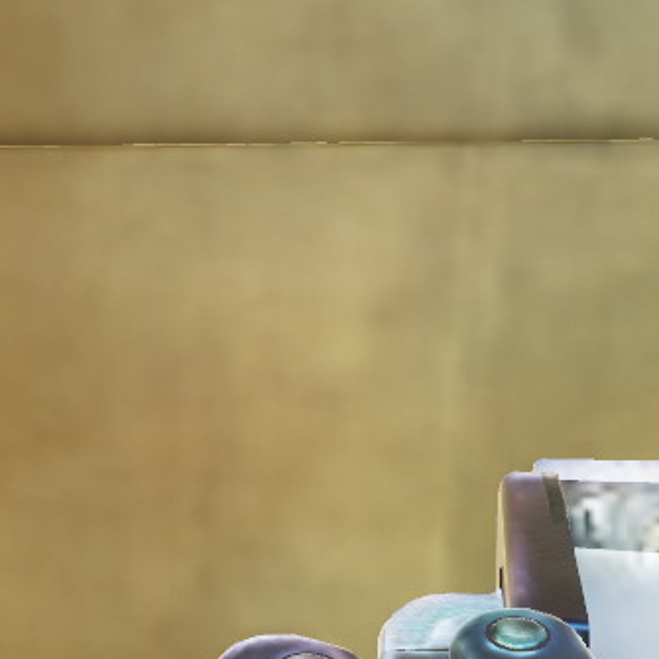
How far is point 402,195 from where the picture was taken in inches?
15.15

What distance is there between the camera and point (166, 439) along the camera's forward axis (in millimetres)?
398

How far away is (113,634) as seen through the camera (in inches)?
16.33

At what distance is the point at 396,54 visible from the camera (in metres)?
0.38

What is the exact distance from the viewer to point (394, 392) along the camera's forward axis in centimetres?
40.3

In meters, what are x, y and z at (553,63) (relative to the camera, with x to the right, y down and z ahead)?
(0.059, -0.070, 0.384)

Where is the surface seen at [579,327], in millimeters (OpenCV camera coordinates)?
(70, -1, 405)

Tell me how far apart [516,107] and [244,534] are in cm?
14.1

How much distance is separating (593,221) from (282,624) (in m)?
0.15

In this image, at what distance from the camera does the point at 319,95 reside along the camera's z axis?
14.86 inches

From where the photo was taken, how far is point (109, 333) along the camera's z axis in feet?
1.26

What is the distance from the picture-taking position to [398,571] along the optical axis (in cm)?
42.2

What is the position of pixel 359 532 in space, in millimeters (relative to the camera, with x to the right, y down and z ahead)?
(9, 59, 415)

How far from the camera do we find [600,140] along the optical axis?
15.34 inches
